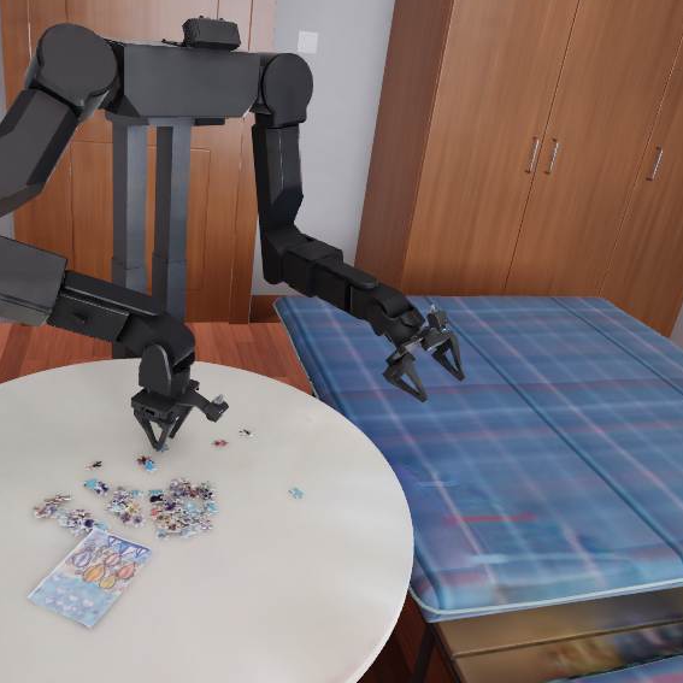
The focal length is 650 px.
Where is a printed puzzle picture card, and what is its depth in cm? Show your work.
Position in the image: (86, 593)
Endpoints: (58, 612), (124, 538)
Span in pixels = sqrt((124 - 58)^2 + (612 - 538)^2) = 99 px
Real span ≈ 12.5 cm
Distance from the camera = focal length * real span / span in pixels = 650 * 12.5 / 99 = 82.1 cm
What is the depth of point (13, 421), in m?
1.089
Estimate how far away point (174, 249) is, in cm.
138.3
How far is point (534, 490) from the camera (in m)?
1.266
